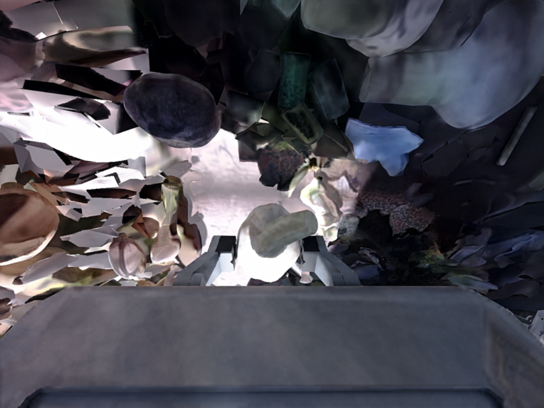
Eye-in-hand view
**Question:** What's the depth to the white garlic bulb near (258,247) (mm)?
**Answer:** 124 mm from the camera.

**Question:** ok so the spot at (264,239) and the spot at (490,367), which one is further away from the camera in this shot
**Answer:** The spot at (264,239) is further.

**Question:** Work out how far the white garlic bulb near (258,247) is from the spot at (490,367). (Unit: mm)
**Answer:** Close to 100 mm.

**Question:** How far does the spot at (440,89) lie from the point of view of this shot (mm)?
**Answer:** 120 mm.

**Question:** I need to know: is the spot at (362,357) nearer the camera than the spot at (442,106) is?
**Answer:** Yes.

